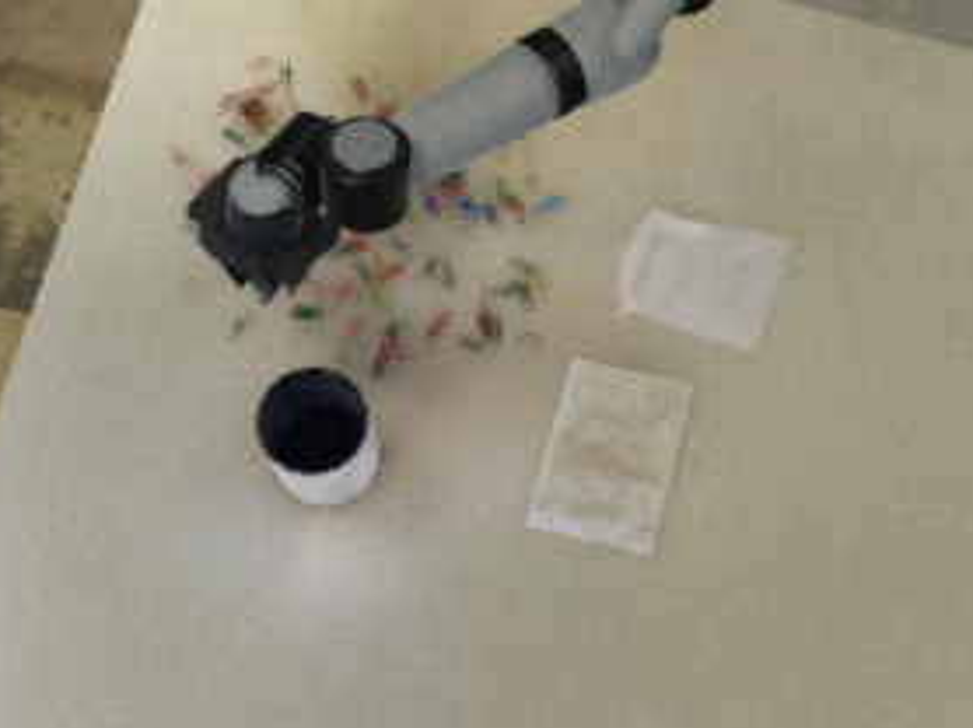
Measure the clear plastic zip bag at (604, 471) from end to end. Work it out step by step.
Actual span ~ 14.1 cm
Endpoints: (588, 538), (630, 371)
Apparent span = sqrt((630 - 588)**2 + (538 - 371)**2) = 172 px
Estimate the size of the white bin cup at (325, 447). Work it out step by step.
Actual span ~ 11.4 cm
Endpoints: (288, 374), (351, 499)
Apparent span = sqrt((351 - 288)**2 + (499 - 374)**2) = 140 px
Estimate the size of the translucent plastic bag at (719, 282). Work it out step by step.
Actual span ~ 12.5 cm
Endpoints: (623, 259), (772, 295)
Apparent span = sqrt((772 - 623)**2 + (295 - 259)**2) = 153 px
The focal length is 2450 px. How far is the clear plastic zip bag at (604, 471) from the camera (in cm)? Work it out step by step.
Depth = focal length * actual span / apparent span = 2450 * 14.1 / 172 = 200.8 cm
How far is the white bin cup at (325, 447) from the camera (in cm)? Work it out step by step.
Depth = focal length * actual span / apparent span = 2450 * 11.4 / 140 = 199.5 cm
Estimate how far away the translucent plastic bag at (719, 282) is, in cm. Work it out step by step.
Depth = focal length * actual span / apparent span = 2450 * 12.5 / 153 = 200.2 cm
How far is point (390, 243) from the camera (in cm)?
198.9
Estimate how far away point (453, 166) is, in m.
1.72
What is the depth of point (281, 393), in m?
1.88
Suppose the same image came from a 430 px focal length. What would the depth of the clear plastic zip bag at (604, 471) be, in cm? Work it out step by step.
Depth = focal length * actual span / apparent span = 430 * 14.1 / 172 = 35.2 cm
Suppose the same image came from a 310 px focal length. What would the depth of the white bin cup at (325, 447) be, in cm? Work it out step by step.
Depth = focal length * actual span / apparent span = 310 * 11.4 / 140 = 25.2 cm
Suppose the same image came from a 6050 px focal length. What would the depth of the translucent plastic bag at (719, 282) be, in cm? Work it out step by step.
Depth = focal length * actual span / apparent span = 6050 * 12.5 / 153 = 494.3 cm
